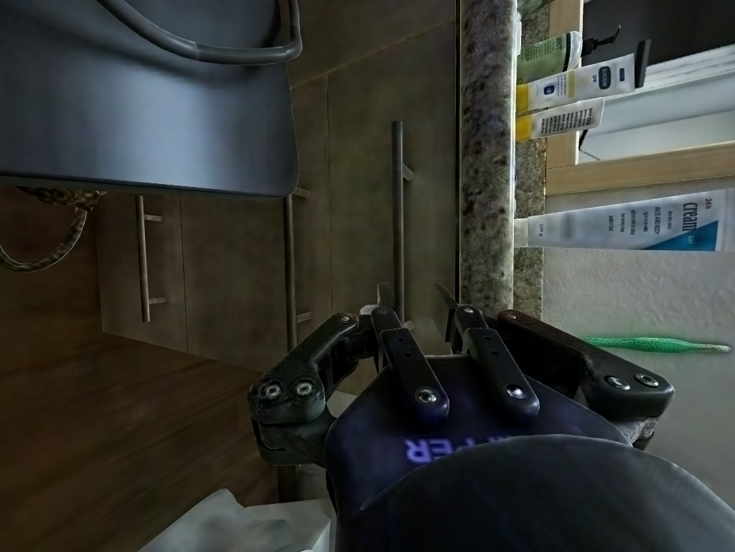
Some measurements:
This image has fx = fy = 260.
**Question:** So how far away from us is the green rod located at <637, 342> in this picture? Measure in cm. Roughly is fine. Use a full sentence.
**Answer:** The distance between the lens and the green rod located at <637, 342> is 55 centimetres.

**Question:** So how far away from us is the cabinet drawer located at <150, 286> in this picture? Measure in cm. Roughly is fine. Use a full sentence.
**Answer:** The distance between the lens and the cabinet drawer located at <150, 286> is 48 centimetres.

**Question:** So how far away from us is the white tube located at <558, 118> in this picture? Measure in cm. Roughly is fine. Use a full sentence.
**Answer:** The distance between the lens and the white tube located at <558, 118> is 39 centimetres.

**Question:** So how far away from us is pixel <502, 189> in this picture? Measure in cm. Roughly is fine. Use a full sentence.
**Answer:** The distance between the lens and pixel <502, 189> is 18 centimetres.

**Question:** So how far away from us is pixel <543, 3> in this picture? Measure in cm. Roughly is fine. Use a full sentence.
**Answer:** The distance between the lens and pixel <543, 3> is 57 centimetres.

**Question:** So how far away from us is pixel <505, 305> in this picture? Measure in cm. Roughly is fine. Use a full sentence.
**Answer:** The distance between the lens and pixel <505, 305> is 19 centimetres.

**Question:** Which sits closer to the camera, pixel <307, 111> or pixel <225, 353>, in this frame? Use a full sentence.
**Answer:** Comparing pixel <307, 111> with pixel <225, 353>, the nearer to the camera is pixel <307, 111>.

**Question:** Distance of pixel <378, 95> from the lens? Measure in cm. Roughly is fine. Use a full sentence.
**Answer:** In camera coordinates, pixel <378, 95> has a depth of 26 centimetres.

